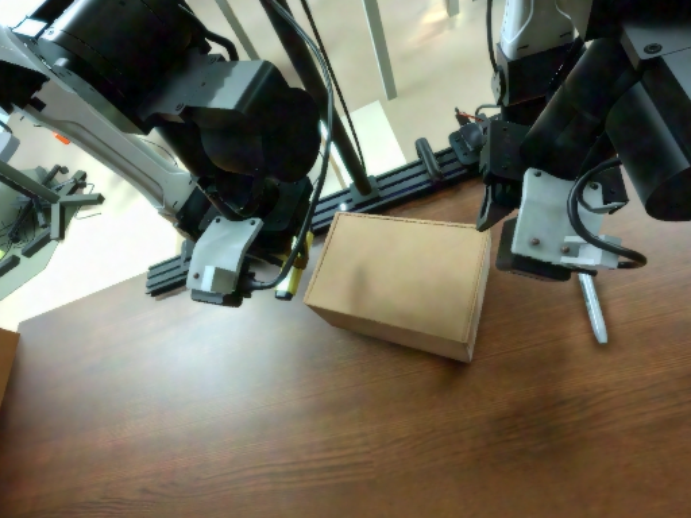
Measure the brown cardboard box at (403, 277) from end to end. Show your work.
True size ≈ 19.9 cm
Endpoints: (318, 258), (484, 296)
Apparent size = √((484 − 318)² + (296 − 258)²) = 170 px
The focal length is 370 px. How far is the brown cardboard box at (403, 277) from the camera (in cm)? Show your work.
Distance = focal length × true size ÷ apparent size = 370 × 19.9 ÷ 170 = 43.3 cm
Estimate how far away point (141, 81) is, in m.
0.222
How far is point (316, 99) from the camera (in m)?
0.442
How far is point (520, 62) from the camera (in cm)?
40.5
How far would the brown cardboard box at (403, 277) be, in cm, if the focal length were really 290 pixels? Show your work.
Distance = focal length × true size ÷ apparent size = 290 × 19.9 ÷ 170 = 33.9 cm
